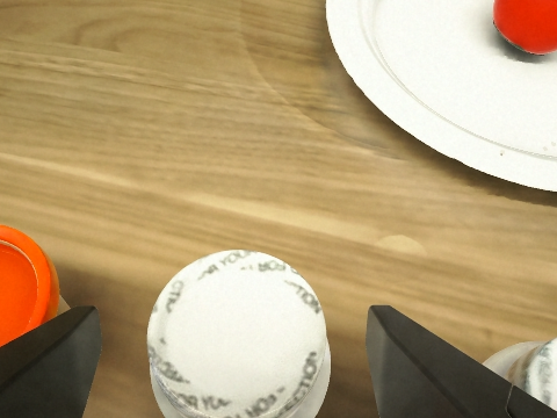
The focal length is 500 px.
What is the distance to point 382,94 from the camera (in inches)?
8.99

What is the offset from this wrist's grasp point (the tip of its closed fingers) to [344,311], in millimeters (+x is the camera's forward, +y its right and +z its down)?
(94, 35, 15)

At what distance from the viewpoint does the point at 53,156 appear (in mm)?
231

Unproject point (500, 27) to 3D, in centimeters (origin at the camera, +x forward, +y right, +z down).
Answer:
(25.9, 11.2, -9.2)

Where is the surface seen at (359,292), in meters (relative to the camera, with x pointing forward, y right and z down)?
(0.202, 0.032, 0.033)

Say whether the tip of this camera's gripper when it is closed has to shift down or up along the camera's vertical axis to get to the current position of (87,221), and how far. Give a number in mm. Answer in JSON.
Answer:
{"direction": "up", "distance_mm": 20}

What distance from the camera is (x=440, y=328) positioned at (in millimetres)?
196

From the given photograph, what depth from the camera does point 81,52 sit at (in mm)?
266

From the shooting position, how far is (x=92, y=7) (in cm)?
28.5

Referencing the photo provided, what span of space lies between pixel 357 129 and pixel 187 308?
15.8 cm

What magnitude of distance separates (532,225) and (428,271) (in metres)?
0.05

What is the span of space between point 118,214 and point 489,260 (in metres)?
0.16

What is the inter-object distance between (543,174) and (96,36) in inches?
9.13

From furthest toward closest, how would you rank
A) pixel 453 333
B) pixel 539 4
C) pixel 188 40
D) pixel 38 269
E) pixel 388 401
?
pixel 188 40 > pixel 539 4 > pixel 453 333 > pixel 38 269 > pixel 388 401

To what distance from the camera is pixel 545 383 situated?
0.10 meters

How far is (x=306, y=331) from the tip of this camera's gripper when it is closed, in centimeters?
1.6

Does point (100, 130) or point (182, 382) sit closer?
point (182, 382)

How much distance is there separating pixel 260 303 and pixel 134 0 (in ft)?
0.79

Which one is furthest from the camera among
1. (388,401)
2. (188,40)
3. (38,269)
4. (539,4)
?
(188,40)

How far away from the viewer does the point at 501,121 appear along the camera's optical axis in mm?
248

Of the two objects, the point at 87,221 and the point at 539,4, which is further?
the point at 539,4

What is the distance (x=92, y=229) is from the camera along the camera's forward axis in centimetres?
21.3

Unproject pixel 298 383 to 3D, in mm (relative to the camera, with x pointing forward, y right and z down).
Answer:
(103, 4, 36)

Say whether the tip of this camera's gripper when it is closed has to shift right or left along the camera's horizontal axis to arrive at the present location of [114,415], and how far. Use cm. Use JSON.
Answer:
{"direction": "left", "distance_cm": 4.9}

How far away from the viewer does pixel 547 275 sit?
0.684 ft

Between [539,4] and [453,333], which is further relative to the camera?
[539,4]

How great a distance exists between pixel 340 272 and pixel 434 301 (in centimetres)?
3.8
